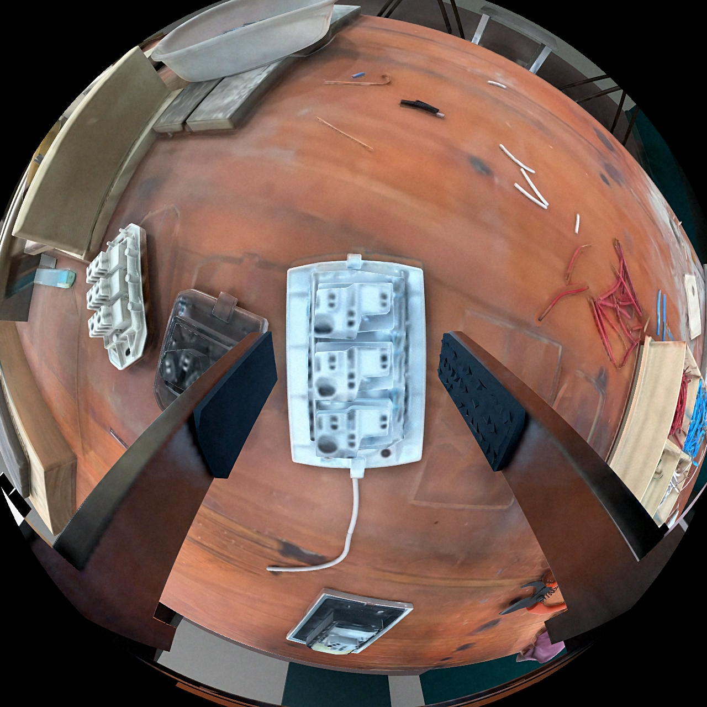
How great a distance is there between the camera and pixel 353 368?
0.355 ft

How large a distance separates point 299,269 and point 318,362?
55mm

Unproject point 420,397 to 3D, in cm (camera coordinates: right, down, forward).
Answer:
(3.6, 2.4, 13.3)

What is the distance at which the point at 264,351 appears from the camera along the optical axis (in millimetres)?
85

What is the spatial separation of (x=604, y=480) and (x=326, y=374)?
9.9cm

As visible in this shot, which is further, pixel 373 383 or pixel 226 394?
pixel 373 383

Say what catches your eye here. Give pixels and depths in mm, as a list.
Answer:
- white wire [355,501]: 141 mm
- orange-handled cutting pliers [536,583]: 146 mm
- off-white electrical module [116,326]: 116 mm
- white electrical fitting [370,394]: 123 mm

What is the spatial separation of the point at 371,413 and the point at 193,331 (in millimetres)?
102

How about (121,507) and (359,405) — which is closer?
(121,507)

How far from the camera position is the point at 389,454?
13.4cm

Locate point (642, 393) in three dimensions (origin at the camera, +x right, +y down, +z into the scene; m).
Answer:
(0.264, 0.037, 0.128)

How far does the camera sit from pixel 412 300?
0.431 feet

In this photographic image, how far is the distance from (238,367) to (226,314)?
8.3cm

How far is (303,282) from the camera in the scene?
0.13 m

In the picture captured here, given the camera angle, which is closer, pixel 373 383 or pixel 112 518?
pixel 112 518

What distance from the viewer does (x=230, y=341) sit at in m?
0.13

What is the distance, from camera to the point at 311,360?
0.12m

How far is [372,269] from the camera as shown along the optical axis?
5.14 inches
